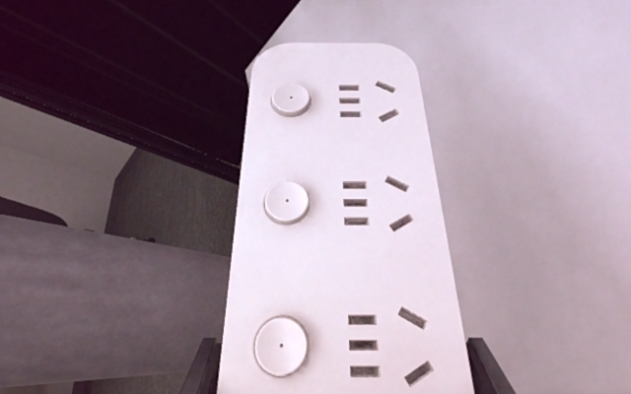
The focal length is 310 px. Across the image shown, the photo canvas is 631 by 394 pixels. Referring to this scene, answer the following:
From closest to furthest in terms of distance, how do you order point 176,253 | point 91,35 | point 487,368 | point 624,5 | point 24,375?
1. point 487,368
2. point 624,5
3. point 24,375
4. point 176,253
5. point 91,35

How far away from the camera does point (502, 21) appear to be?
0.687ft

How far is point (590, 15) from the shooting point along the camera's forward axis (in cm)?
17.3

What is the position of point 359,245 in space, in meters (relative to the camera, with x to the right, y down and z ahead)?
(0.013, 0.015, 0.095)

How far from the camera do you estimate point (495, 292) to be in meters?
0.166

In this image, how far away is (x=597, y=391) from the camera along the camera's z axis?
130 mm

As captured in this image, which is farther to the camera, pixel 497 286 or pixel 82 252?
pixel 82 252

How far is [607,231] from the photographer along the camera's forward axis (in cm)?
14.2

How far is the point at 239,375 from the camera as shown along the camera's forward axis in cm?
8.1

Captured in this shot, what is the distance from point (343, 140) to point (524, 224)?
121 millimetres

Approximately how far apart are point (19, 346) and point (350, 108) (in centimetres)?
34.3

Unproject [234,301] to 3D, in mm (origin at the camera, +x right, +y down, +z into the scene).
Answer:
(-23, 30, 89)

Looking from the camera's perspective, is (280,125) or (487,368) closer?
(487,368)

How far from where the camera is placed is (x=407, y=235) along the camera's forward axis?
0.097m

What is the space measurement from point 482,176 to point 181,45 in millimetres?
1294

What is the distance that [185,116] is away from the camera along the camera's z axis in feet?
4.843

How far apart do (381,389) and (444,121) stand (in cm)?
18.7

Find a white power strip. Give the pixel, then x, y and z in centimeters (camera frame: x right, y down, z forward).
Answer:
[360,305], at (1.3, 3.1, 8.8)
